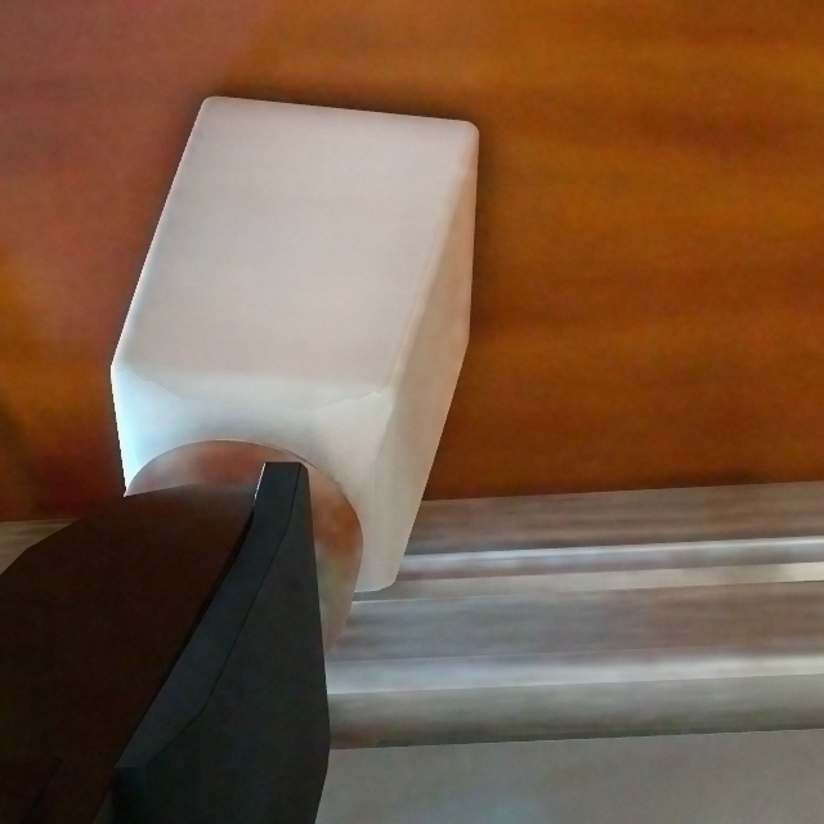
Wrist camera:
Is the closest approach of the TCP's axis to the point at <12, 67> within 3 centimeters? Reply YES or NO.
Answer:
NO
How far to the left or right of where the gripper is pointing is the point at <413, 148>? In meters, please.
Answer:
left by 0.028 meters
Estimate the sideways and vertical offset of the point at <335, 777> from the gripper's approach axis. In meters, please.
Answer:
left by 0.041 meters, down by 0.061 meters
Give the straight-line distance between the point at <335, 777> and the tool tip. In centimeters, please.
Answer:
10.1 centimeters
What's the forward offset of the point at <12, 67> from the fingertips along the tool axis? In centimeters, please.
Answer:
9.2 centimeters
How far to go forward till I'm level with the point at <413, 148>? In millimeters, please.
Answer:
84 millimeters
